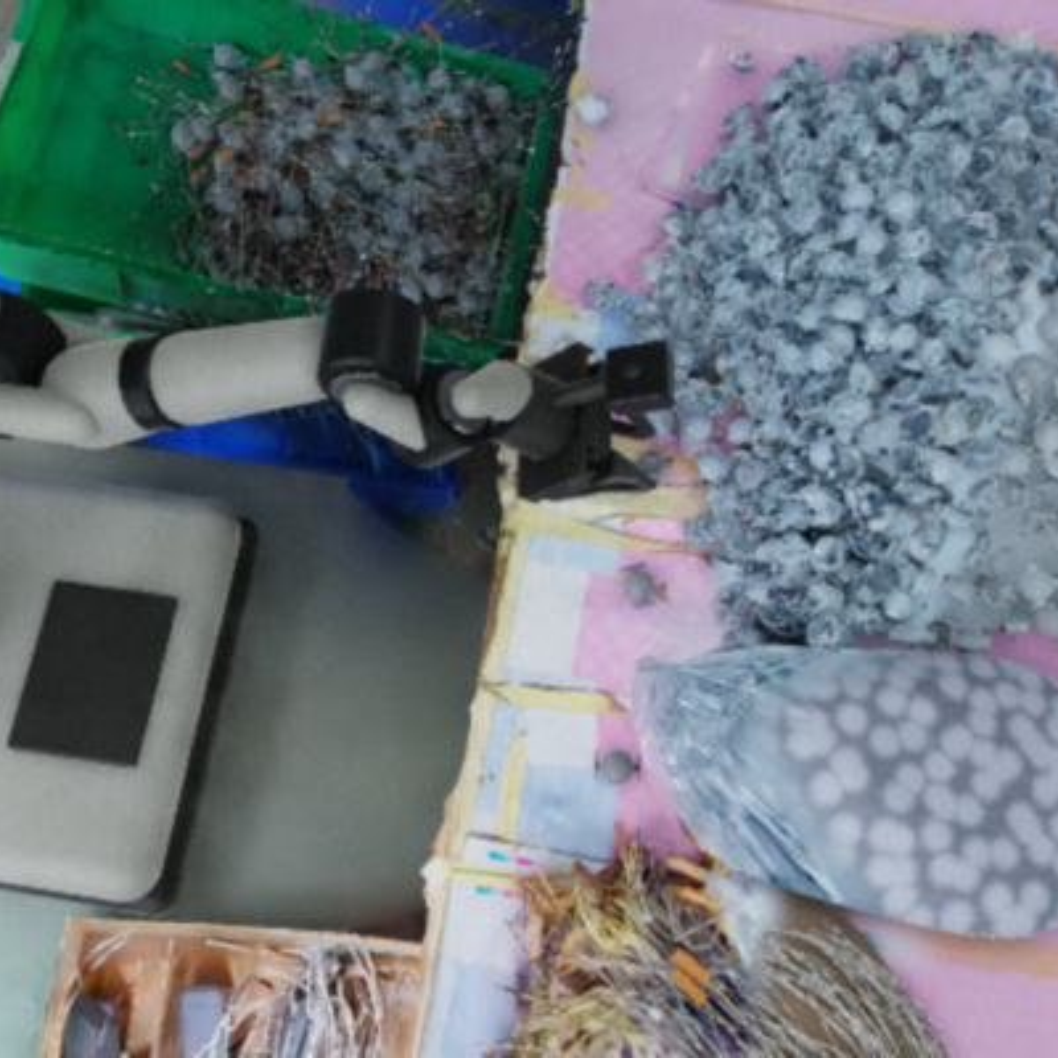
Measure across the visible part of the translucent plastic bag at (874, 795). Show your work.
True size ≈ 17.4 cm
Edge pixels: (866, 912), (886, 651)
Apparent size = √((886 − 866)² + (912 − 651)²) = 262 px
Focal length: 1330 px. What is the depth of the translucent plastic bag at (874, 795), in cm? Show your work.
Depth = focal length × true size / apparent size = 1330 × 17.4 / 262 = 88.3 cm
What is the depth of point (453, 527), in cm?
177.0
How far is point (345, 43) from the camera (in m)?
1.44
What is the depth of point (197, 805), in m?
1.56
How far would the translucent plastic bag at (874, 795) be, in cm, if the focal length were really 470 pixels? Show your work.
Depth = focal length × true size / apparent size = 470 × 17.4 / 262 = 31.2 cm
